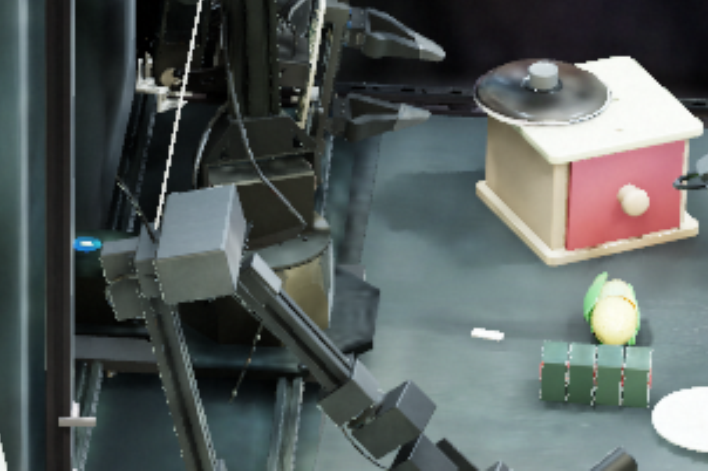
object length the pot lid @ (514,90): 0.4ft
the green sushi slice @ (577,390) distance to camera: 14.7ft
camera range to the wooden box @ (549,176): 15.4ft
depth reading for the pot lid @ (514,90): 15.5ft
